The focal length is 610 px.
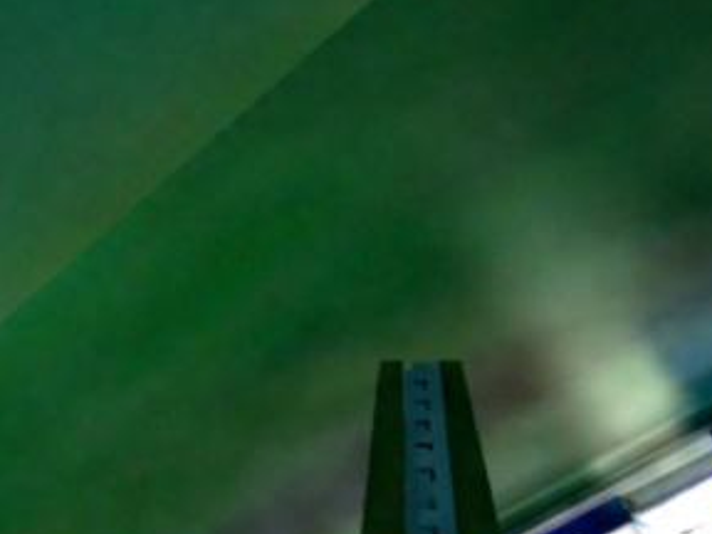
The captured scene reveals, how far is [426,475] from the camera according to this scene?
0.072m

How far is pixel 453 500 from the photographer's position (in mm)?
68

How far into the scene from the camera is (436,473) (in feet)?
0.235

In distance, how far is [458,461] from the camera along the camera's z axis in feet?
0.239

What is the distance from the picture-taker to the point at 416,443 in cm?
7.6

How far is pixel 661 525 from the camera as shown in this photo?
1.815 feet

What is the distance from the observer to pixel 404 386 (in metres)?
0.086

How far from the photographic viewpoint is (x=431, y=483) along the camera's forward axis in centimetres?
7.0
